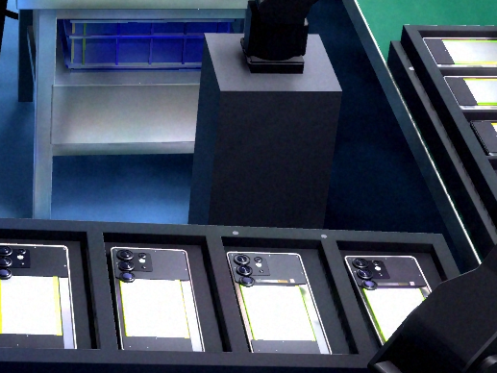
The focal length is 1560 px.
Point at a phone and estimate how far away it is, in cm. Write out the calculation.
Location: (164, 314)
Edges: (115, 304), (195, 295)
Span in the image = sqrt((195 - 115)^2 + (304 - 295)^2) = 81 px
Real span: about 8.0 cm
Distance = focal length * real span / span in the image = 1560 * 8.0 / 81 = 154.1 cm
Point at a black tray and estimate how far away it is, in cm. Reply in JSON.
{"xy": [481, 162], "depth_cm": 163.8}
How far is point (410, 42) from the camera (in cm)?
187.5
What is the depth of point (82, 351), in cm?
139.5
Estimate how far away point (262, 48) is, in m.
1.775
